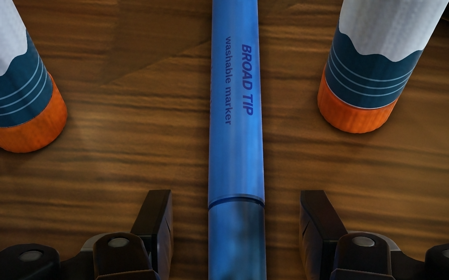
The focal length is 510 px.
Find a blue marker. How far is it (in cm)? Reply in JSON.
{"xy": [239, 64], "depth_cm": 18.1}
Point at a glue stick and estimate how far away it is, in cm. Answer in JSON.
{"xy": [394, 33], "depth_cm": 14.0}
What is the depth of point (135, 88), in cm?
19.9
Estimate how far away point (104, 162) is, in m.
0.183
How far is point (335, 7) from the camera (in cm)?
22.0
